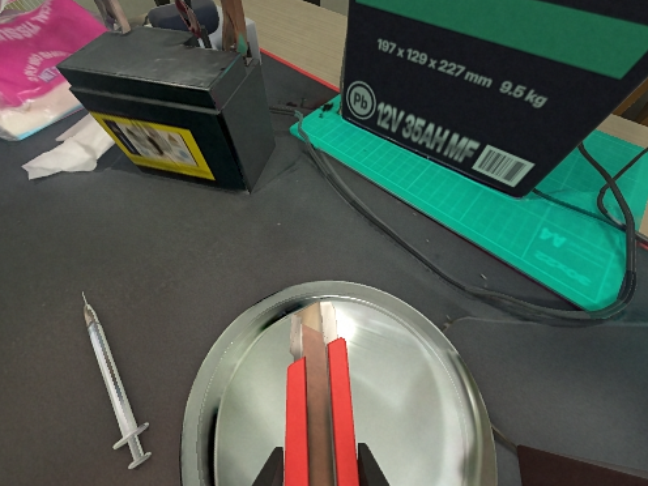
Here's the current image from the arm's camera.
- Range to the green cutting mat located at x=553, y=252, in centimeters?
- 18.6 cm
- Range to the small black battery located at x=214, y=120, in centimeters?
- 16.2 cm
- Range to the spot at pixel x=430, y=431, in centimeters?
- 12.9 cm
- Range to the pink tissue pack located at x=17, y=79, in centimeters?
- 26.2 cm
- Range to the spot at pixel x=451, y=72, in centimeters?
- 18.2 cm
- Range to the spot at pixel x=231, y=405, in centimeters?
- 13.7 cm
